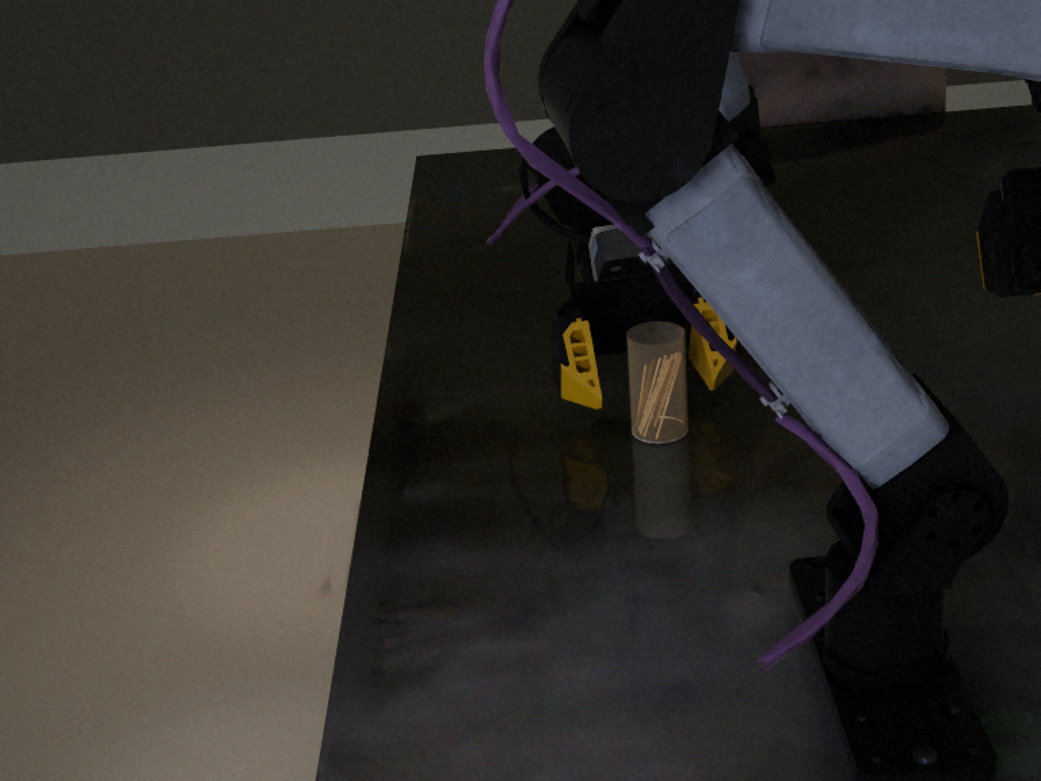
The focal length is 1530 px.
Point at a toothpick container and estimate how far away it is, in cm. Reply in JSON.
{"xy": [648, 345], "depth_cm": 108.6}
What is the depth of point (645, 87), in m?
0.64
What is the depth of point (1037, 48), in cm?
67.4
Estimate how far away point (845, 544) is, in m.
0.82
